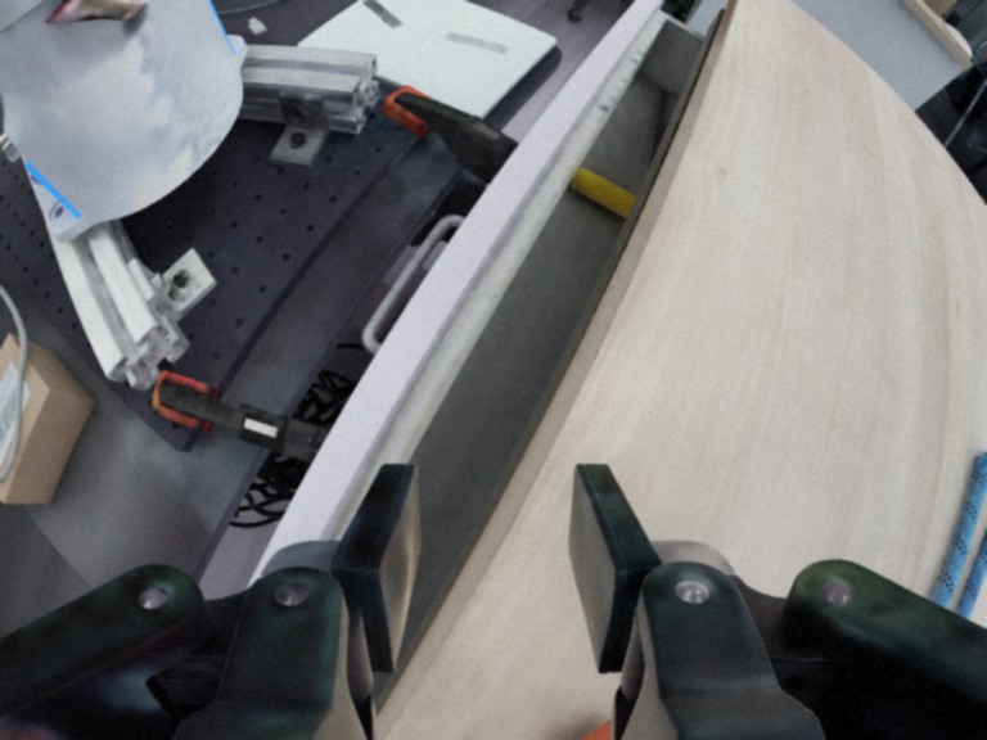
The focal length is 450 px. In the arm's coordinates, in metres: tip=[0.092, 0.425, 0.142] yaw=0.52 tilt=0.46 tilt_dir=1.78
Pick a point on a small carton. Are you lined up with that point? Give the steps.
Small carton: pixel (54, 395)
Going straight down, the gripper lands at: (446, 480)
Gap right in the image ≈ -0.258 m
Gap up in the image ≈ 0.031 m
Image right, in the arm's axes = (cos(yaw), sin(yaw)) = (cos(0.52), sin(0.52)) = (0.868, 0.497)
Image up, in the arm's axes = (-sin(yaw), cos(yaw)) = (-0.497, 0.868)
Move = gap right × image right + gap up × image up = -0.258 × (0.868, 0.497) + 0.031 × (-0.497, 0.868) = (-0.239, -0.101) m
Target = tip + move = (0.092, 0.425) + (-0.239, -0.101) = (-0.147, 0.324) m
Distance to move = √((-0.239)² + (-0.101)²) = 0.259 m
Lined up (within 0.02 m)? 0.259 ≥ 0.02, so no
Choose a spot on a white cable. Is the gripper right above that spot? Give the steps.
White cable: pixel (18, 409)
Going straight down, the gripper lands at: (446, 480)
Gap right in the image ≈ -0.285 m
Gap up in the image ≈ 0.019 m
Image right, in the arm's axes = (cos(yaw), sin(yaw)) = (cos(0.52), sin(0.52)) = (0.868, 0.497)
Image up, in the arm's axes = (-sin(yaw), cos(yaw)) = (-0.497, 0.868)
Move = gap right × image right + gap up × image up = -0.285 × (0.868, 0.497) + 0.019 × (-0.497, 0.868) = (-0.257, -0.125) m
Target = tip + move = (0.092, 0.425) + (-0.257, -0.125) = (-0.165, 0.300) m
Distance to move = √((-0.257)² + (-0.125)²) = 0.286 m
Lined up (within 0.02 m)? 0.286 ≥ 0.02, so no
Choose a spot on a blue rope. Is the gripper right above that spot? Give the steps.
Blue rope: pixel (959, 545)
Going straight down, the gripper lands at: (446, 480)
Gap right in the image ≈ 0.291 m
Gap up in the image ≈ -0.062 m
Image right, in the arm's axes = (cos(yaw), sin(yaw)) = (cos(0.52), sin(0.52)) = (0.868, 0.497)
Image up, in the arm's axes = (-sin(yaw), cos(yaw)) = (-0.497, 0.868)
Move = gap right × image right + gap up × image up = 0.291 × (0.868, 0.497) + (-0.062) × (-0.497, 0.868) = (0.283, 0.091) m
Target = tip + move = (0.092, 0.425) + (0.283, 0.091) = (0.375, 0.516) m
Distance to move = √(0.283² + 0.091²) = 0.297 m
Lined up (within 0.02 m)? 0.297 ≥ 0.02, so no
